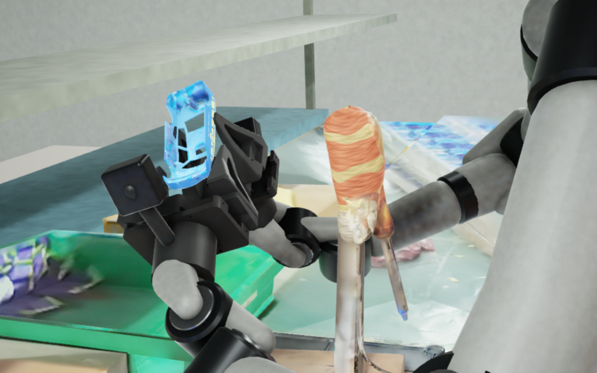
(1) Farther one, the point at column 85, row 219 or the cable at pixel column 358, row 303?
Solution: the point at column 85, row 219
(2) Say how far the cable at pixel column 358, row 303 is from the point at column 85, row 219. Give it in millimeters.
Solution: 1147mm
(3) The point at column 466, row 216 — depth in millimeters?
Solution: 1023mm
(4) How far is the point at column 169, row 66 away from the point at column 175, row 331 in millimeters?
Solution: 863mm
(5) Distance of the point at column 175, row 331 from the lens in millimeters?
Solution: 681mm
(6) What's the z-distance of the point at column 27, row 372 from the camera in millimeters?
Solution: 980mm
